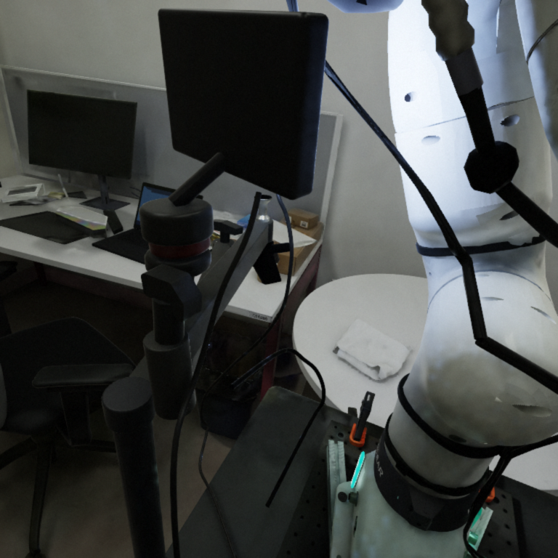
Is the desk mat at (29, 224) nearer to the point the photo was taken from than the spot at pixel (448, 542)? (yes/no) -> No
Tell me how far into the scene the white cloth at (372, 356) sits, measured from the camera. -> 1.023 m
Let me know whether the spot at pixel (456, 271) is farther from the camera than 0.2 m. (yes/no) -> Yes
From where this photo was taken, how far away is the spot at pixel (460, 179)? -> 0.277 m
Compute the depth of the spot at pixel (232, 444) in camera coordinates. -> 1.622 m
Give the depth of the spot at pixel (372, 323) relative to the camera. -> 1.208 m
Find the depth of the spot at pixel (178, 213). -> 0.235 m
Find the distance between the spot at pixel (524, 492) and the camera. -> 0.622 m
